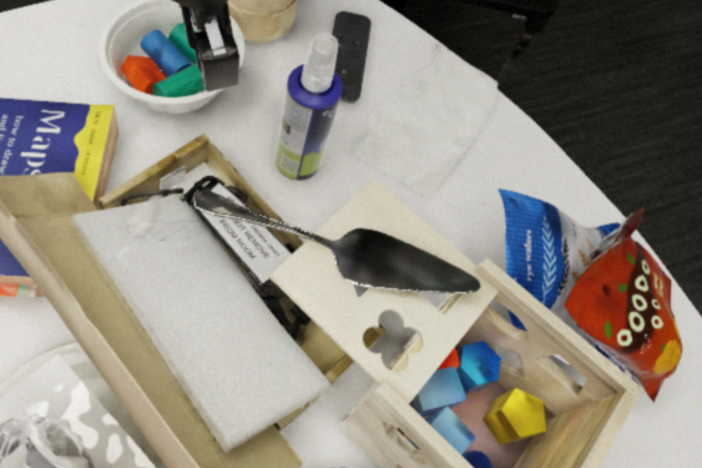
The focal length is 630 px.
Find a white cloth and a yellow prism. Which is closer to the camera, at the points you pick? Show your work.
White cloth: at (390, 139), depth ~ 72.0 cm
Yellow prism: at (519, 421), depth ~ 52.1 cm
Depths: 52.1 < 72.0
Closer to the camera: yellow prism
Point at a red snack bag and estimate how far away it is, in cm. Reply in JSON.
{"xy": [629, 292], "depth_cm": 55.5}
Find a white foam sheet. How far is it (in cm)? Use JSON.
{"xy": [195, 308], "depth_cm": 51.5}
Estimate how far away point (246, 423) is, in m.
0.45
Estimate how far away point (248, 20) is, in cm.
74.1
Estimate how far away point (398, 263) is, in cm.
48.6
